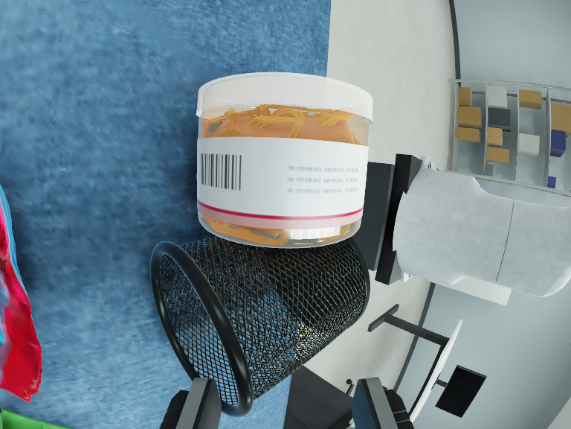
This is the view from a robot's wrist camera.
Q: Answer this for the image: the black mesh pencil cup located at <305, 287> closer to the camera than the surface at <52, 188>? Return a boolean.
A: false
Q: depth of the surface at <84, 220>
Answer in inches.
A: 4.3
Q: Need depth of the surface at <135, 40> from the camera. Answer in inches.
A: 4.1
